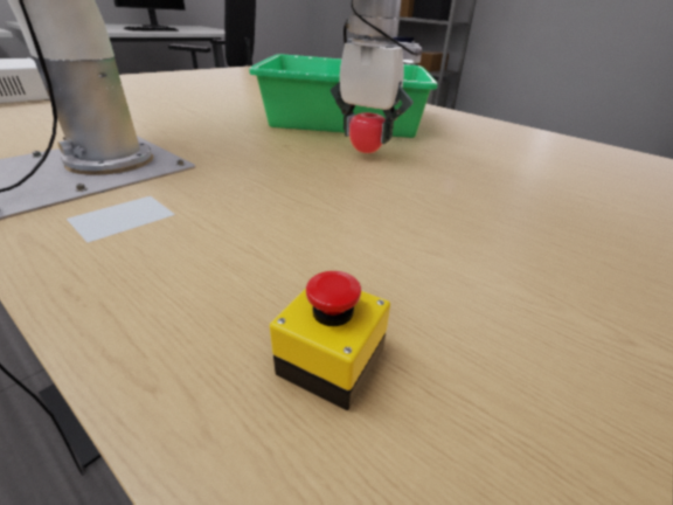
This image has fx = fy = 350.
[request] Find the real distance, not the image one, between the red fruit at [370, 128] and the stop button at [321, 332]. Answer in a sentence.
[reply] I get 496 millimeters.
[request] Say the depth of the point at [82, 35]. Answer in a sentence.
[reply] It's 509 millimeters away.
[request] Measure the straight-line distance from the point at [577, 440] to the point at [332, 455]. Tell me briefly.
[reply] Looks like 178 millimeters.
[request] Please tell me the depth of the stop button at [321, 332] as seen from the camera. Tell me briefly.
[reply] Approximately 250 millimeters.
[request] How far does the red fruit at [370, 128] lie from the point of view of this shot? Tell me briefly.
[reply] About 649 millimeters.
